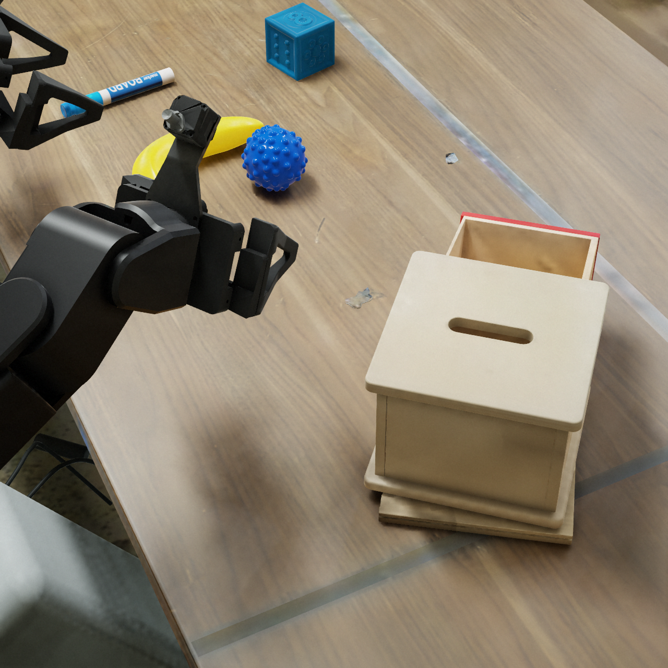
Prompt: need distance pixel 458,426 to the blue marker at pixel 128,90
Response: 2.1 feet

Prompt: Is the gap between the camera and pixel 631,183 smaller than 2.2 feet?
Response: no

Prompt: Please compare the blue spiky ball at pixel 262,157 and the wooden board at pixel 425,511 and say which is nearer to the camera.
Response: the wooden board

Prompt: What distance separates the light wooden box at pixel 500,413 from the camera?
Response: 3.0 feet

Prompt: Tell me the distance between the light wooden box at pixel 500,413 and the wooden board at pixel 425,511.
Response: 0.4 feet

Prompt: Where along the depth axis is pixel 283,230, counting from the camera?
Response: 4.1 feet

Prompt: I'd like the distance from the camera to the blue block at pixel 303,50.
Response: 4.7 feet

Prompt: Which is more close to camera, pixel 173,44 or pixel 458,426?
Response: pixel 458,426

